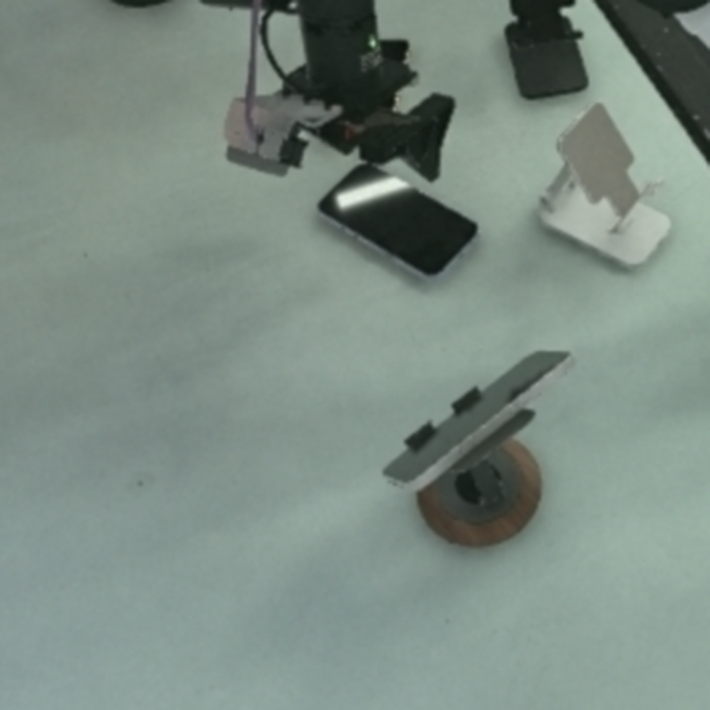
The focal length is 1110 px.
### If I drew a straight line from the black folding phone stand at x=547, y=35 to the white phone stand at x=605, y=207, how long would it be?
roughly 19.4 centimeters

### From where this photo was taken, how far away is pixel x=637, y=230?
roughly 93.1 centimeters

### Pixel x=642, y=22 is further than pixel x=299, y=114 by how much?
roughly 29.9 centimeters

